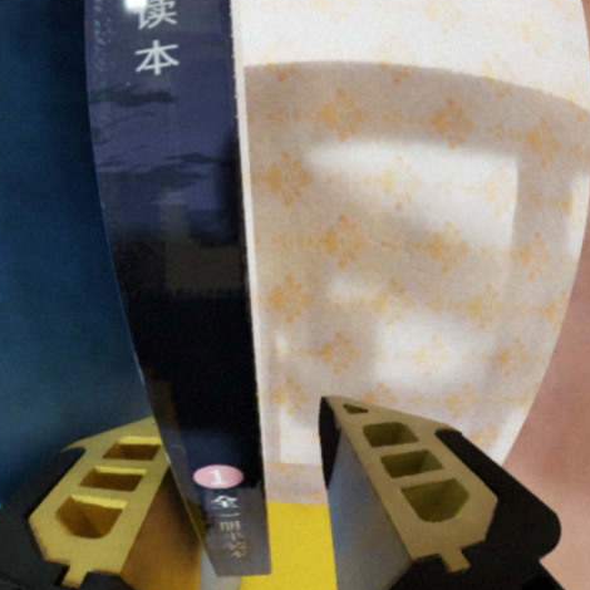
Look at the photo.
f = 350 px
Query: Guess how far the dark book at (211, 363) is from the lens. I need it in cm.
Result: about 4.2cm
Query: camera to pixel (181, 392) distance pls
I need it in cm.
Result: about 4.3cm
Query: the depth at pixel (559, 423)? I need it in cm.
Result: about 20.7cm
